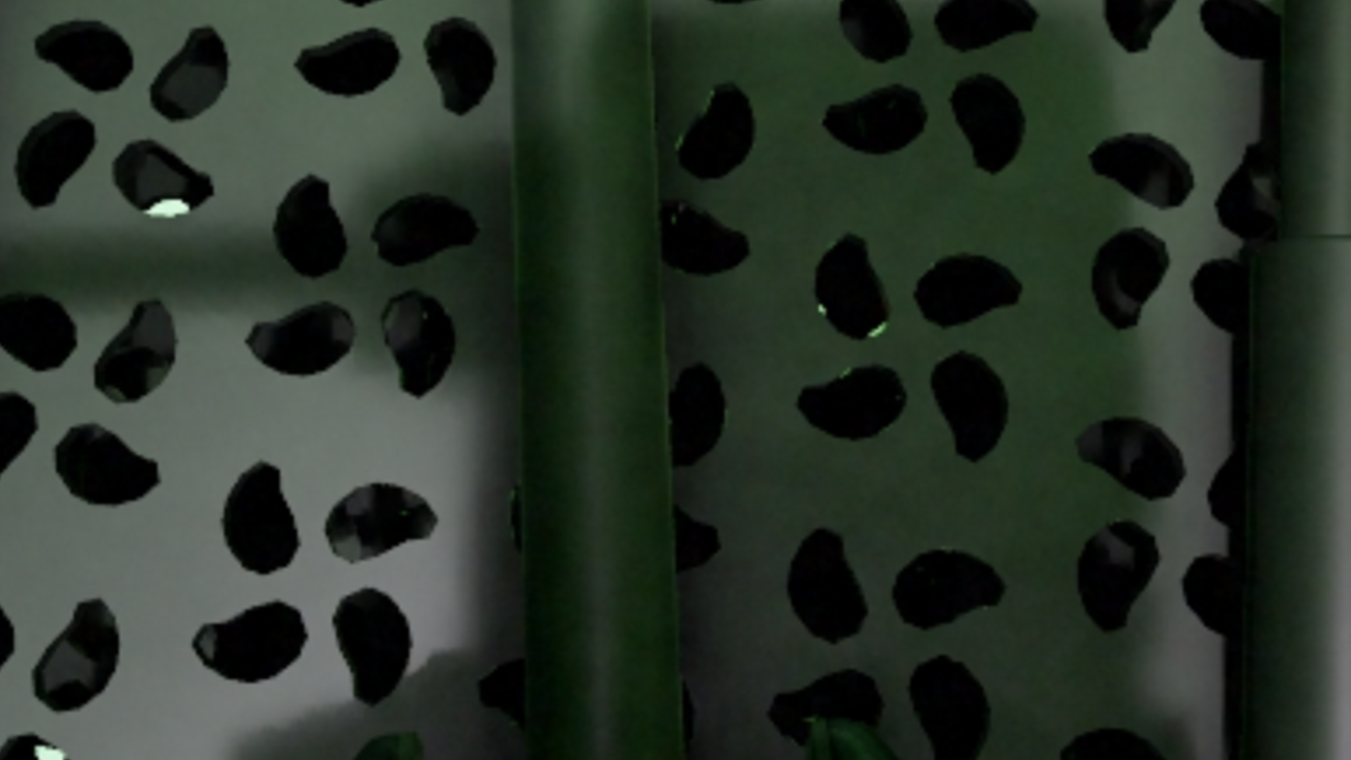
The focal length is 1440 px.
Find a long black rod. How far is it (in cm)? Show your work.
Pixel: (600, 733)
Endpoints: (518, 410), (667, 406)
Apparent size = sqrt((667 - 518)**2 + (410 - 406)**2) = 149 px
Physical size ~ 1.1 cm
Depth = focal length * physical size / apparent size = 1440 * 1.1 / 149 = 10.6 cm
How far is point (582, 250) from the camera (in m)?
0.110
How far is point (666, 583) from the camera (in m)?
0.107
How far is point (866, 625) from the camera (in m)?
0.115
